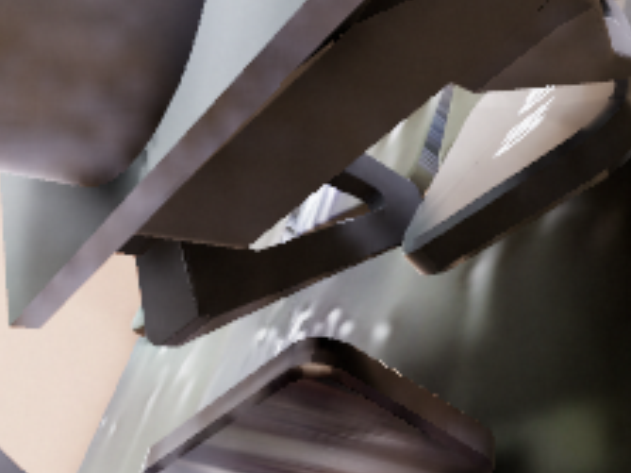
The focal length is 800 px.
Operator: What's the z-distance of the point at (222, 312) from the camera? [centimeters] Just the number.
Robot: 15.3
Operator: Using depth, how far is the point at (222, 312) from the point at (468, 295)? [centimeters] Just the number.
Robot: 11.5
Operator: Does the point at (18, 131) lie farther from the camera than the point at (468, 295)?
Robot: No.
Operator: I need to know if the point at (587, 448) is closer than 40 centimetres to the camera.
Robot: Yes.
